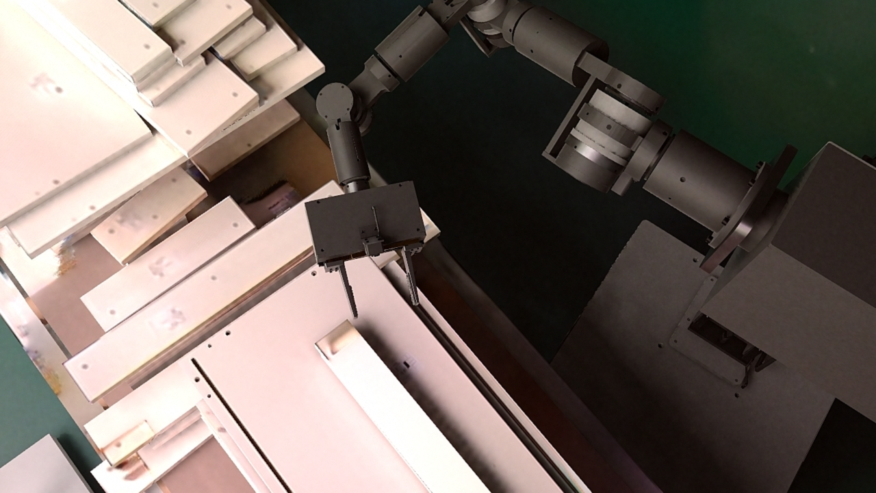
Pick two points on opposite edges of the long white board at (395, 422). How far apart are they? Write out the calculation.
Physical size ≈ 6.2 cm
Endpoints: (384, 432), (418, 405)
Size in the image = √((418 − 384)² + (432 − 405)²) = 43 px
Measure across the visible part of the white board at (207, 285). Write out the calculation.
Physical size ≈ 8.2 cm
Endpoints: (197, 270), (225, 310)
Size in the image = √((225 − 197)² + (310 − 270)²) = 49 px
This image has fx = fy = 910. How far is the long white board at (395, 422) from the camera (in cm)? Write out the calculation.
Depth = focal length × physical size ÷ size in the image = 910 × 6.2 ÷ 43 = 131.2 cm
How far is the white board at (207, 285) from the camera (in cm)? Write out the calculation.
Depth = focal length × physical size ÷ size in the image = 910 × 8.2 ÷ 49 = 152.3 cm
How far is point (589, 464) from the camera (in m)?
1.571
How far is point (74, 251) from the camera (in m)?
1.650
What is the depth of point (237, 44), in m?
1.464
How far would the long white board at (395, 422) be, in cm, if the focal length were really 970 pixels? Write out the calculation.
Depth = focal length × physical size ÷ size in the image = 970 × 6.2 ÷ 43 = 139.9 cm
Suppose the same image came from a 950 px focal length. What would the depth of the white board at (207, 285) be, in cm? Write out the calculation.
Depth = focal length × physical size ÷ size in the image = 950 × 8.2 ÷ 49 = 159.0 cm
